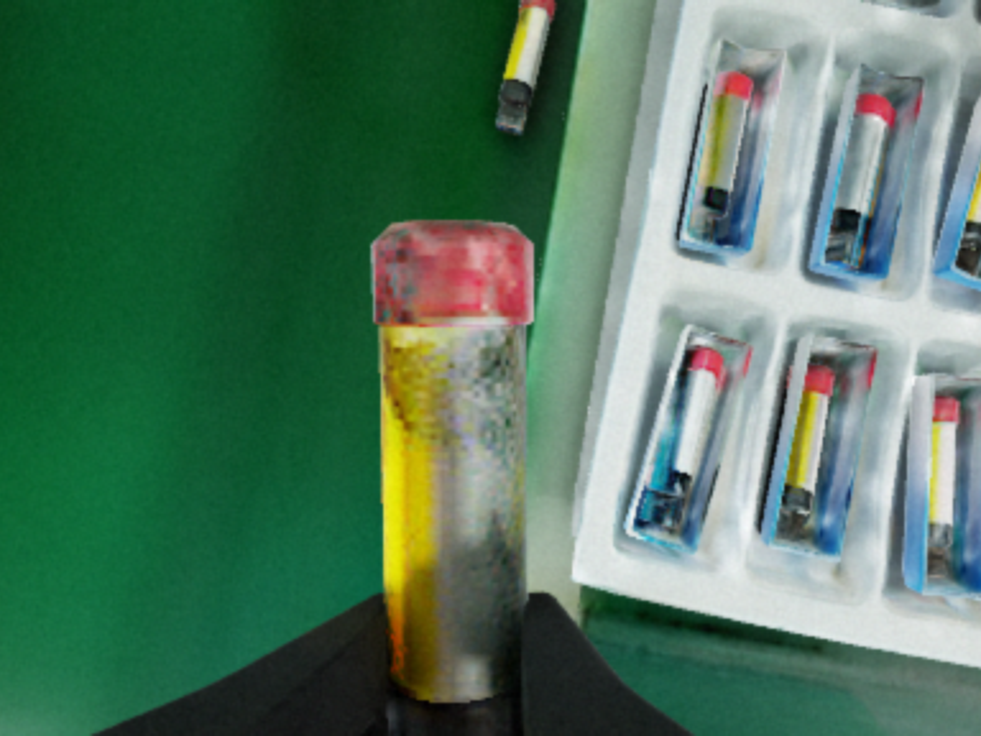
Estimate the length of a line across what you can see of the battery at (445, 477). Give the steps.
Real size ~ 1.5 cm
Edge pixels: (383, 477), (525, 477)
Size in the image = 525 - 383 = 142 px
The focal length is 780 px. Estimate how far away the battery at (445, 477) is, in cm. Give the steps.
Distance from the camera = focal length * real size / size in the image = 780 * 1.5 / 142 = 8.2 cm
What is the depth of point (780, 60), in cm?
29.8
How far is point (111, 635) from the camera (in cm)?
34.9
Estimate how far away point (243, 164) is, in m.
0.377
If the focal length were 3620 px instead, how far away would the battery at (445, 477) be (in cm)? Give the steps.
Distance from the camera = focal length * real size / size in the image = 3620 * 1.5 / 142 = 38.2 cm
